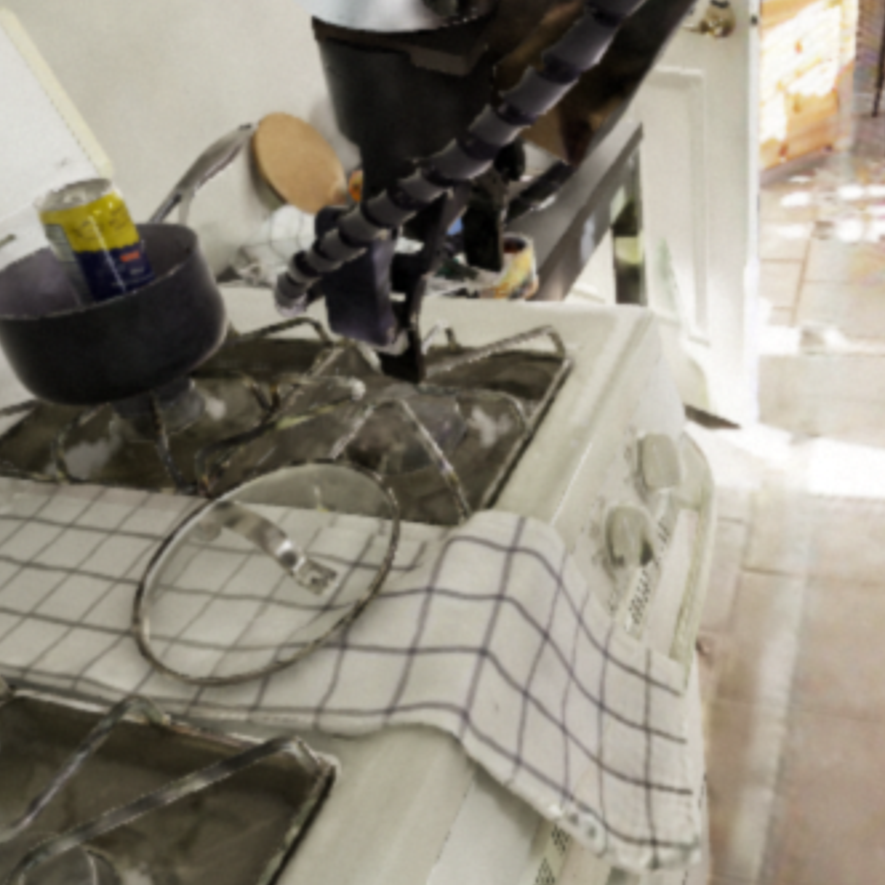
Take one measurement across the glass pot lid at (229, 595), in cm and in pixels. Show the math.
True size ≈ 16.5 cm
Opposite edges: (141, 655), (388, 490)
Apparent size = √((388 − 141)² + (655 − 490)²) = 297 px
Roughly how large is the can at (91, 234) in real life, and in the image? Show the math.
True size ≈ 8.8 cm
Opposite edges: (69, 183), (117, 295)
Apparent size = √((117 − 69)² + (295 − 183)²) = 122 px
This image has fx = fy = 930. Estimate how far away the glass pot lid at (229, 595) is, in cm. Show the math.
Distance from the camera = focal length × true size ÷ apparent size = 930 × 16.5 ÷ 297 = 51.7 cm
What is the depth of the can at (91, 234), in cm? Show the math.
Distance from the camera = focal length × true size ÷ apparent size = 930 × 8.8 ÷ 122 = 67.1 cm
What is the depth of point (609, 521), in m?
0.66
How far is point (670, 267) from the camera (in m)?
2.08
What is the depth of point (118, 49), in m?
1.20
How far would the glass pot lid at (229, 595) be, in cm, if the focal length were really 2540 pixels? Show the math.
Distance from the camera = focal length × true size ÷ apparent size = 2540 × 16.5 ÷ 297 = 141.1 cm
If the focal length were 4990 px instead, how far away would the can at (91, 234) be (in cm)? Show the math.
Distance from the camera = focal length × true size ÷ apparent size = 4990 × 8.8 ÷ 122 = 359.9 cm
